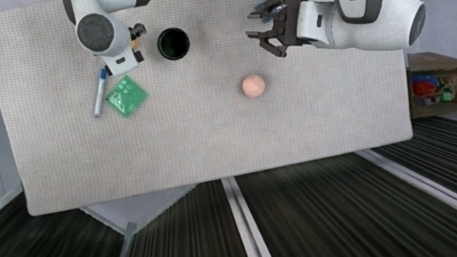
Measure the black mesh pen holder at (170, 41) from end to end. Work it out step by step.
True size ≈ 8.6 cm
Opposite edges: (173, 27), (173, 60)
Size in the image = 60 - 27 = 33 px
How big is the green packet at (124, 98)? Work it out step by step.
True size ≈ 9.6 cm
Opposite edges: (115, 109), (137, 84)
Size in the image = sqrt((137 - 115)^2 + (109 - 84)^2) = 33 px
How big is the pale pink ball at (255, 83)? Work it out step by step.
True size ≈ 6.0 cm
Opposite edges: (246, 93), (261, 78)
Size in the image = sqrt((261 - 246)^2 + (93 - 78)^2) = 21 px
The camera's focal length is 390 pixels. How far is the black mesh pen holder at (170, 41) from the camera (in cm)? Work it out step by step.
Distance from the camera = focal length * true size / size in the image = 390 * 8.6 / 33 = 101.6 cm
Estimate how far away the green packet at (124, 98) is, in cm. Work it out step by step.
Distance from the camera = focal length * true size / size in the image = 390 * 9.6 / 33 = 113.5 cm
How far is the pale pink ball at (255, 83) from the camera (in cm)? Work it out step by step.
Distance from the camera = focal length * true size / size in the image = 390 * 6.0 / 21 = 111.4 cm
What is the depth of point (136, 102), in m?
1.119
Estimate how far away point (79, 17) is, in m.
0.726
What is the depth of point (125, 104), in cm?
111.7
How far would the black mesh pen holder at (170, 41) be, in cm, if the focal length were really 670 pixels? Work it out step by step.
Distance from the camera = focal length * true size / size in the image = 670 * 8.6 / 33 = 174.6 cm
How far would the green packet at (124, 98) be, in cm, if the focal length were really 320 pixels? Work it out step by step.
Distance from the camera = focal length * true size / size in the image = 320 * 9.6 / 33 = 93.1 cm
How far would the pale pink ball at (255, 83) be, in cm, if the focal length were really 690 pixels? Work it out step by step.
Distance from the camera = focal length * true size / size in the image = 690 * 6.0 / 21 = 197.1 cm
